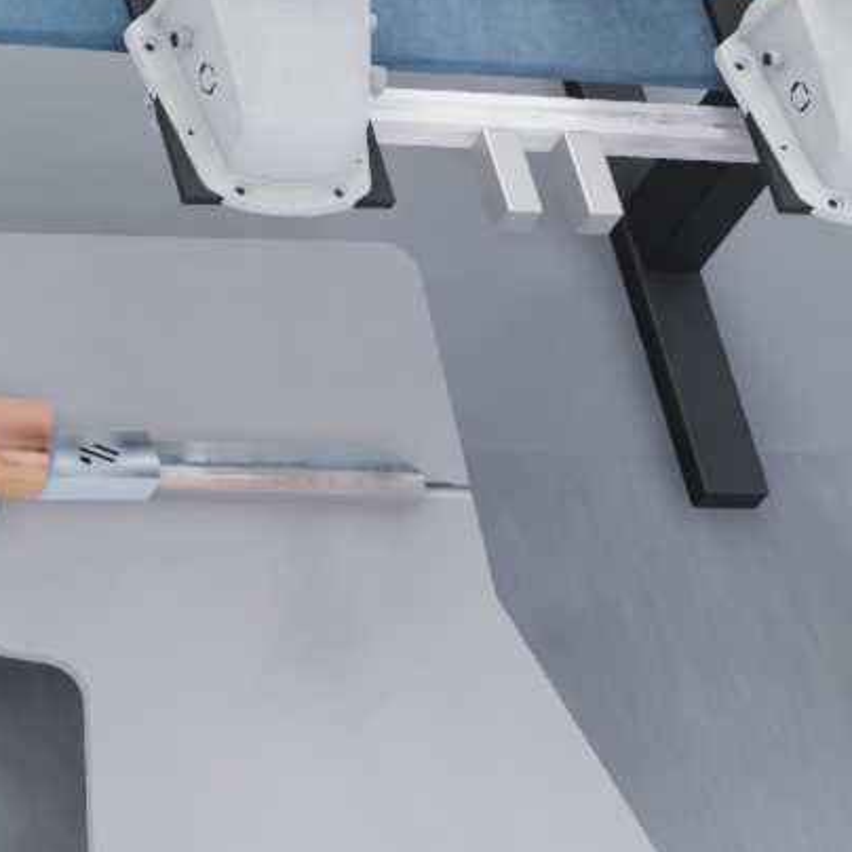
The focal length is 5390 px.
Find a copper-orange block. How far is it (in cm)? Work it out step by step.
Location: (11, 437)
Edge pixels: (1, 495), (9, 399)
Span in pixels = sqrt((9 - 1)^2 + (495 - 399)^2) = 96 px
Real span: about 8.2 cm
Distance = focal length * real span / span in pixels = 5390 * 8.2 / 96 = 460.4 cm
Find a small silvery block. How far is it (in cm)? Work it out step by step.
Location: (87, 458)
Edge pixels: (100, 430), (100, 499)
Span in pixels = 499 - 430 = 69 px
Real span: about 5.7 cm
Distance = focal length * real span / span in pixels = 5390 * 5.7 / 69 = 445.3 cm
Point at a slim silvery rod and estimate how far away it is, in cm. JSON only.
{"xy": [323, 469], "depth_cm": 449.8}
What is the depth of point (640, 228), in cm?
500.8
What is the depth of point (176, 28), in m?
3.923
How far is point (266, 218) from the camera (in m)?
4.912
